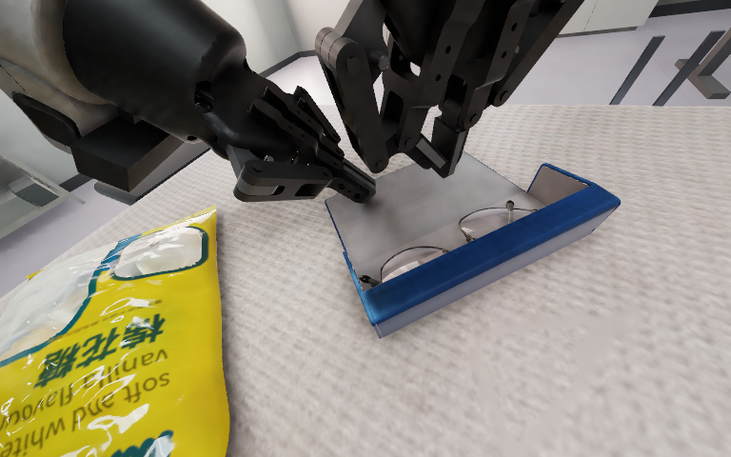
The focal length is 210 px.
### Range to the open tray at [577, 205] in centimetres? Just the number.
12.3

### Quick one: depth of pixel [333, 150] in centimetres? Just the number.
17.1

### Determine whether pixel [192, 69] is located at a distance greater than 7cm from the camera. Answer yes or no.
yes

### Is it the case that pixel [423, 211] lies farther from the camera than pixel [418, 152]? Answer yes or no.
yes

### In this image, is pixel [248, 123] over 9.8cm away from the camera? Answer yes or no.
yes

